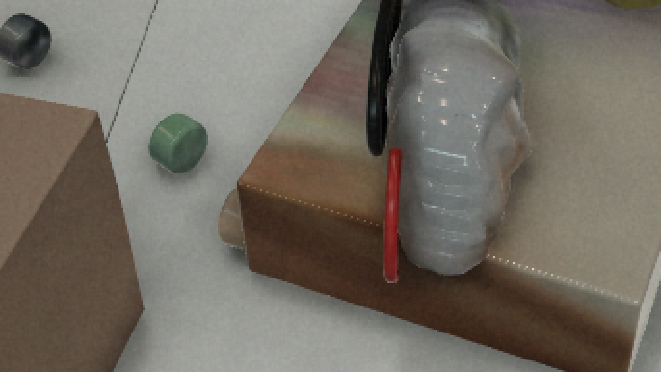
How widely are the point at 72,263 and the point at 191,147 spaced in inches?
4.29

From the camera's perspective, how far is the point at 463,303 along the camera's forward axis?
39.5 centimetres

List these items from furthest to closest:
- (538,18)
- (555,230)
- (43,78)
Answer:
(43,78)
(538,18)
(555,230)

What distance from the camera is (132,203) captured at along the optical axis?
1.508 ft

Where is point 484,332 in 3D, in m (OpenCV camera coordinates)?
(0.049, 0.046, 0.401)

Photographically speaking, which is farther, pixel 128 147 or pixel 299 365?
pixel 128 147

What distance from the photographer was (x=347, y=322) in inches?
16.44

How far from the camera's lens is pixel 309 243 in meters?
0.408

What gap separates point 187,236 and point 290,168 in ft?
0.198

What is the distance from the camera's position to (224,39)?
523mm

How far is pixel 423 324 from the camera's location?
412 millimetres

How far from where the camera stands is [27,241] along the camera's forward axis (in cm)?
33.2

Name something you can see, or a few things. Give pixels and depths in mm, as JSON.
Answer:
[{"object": "dark cylinder", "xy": [24, 39], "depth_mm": 500}]

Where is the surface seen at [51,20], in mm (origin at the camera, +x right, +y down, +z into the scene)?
(-119, -71, 537)

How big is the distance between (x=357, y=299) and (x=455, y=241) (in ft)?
0.199

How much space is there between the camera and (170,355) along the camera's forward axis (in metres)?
0.412

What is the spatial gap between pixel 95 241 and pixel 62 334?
0.029 meters

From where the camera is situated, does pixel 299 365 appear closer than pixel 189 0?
Yes
